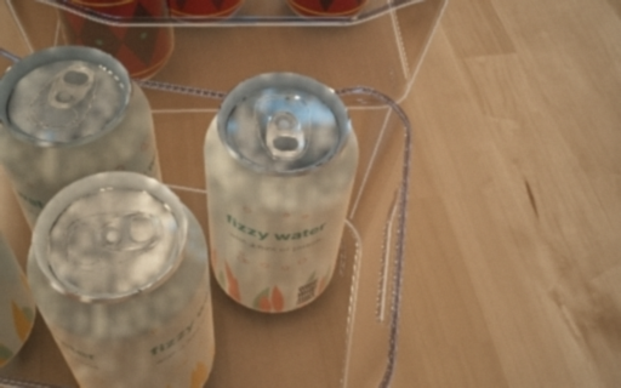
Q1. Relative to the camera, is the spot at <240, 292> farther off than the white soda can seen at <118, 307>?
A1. yep

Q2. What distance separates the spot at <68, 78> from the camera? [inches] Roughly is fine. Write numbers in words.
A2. twelve inches

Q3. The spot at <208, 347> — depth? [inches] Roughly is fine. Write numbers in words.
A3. twelve inches

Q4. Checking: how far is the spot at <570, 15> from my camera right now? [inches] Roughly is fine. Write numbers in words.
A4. twenty-one inches

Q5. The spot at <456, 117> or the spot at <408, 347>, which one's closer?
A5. the spot at <408, 347>

